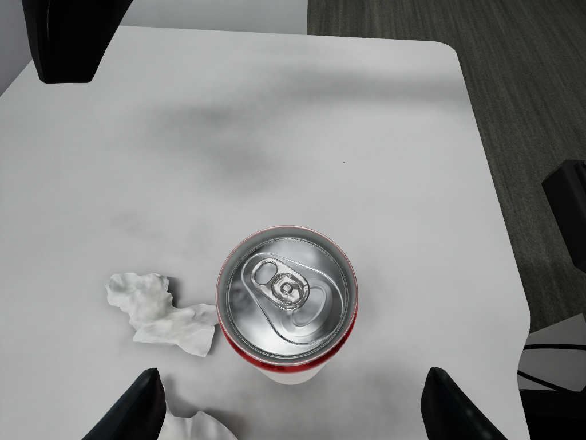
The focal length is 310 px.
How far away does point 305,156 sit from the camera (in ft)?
1.112

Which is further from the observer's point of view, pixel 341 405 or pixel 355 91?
pixel 355 91

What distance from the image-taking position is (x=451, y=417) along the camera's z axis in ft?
0.326

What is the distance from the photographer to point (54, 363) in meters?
0.236

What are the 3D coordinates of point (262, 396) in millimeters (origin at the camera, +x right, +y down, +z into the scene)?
(-22, 129, 225)

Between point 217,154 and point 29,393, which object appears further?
point 217,154

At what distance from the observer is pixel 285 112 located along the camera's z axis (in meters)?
0.374

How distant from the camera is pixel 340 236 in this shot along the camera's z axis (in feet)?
0.950

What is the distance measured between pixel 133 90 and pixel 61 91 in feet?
0.303

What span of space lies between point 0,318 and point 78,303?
6.1cm

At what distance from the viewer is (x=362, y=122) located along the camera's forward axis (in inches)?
14.38

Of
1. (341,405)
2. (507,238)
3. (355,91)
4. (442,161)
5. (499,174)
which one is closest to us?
(341,405)

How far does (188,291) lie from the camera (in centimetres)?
26.4

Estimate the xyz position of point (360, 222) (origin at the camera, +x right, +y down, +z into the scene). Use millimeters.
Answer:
(65, 2, 297)

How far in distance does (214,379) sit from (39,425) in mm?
123

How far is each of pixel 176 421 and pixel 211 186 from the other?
0.205 meters

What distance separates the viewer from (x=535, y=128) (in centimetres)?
139.7
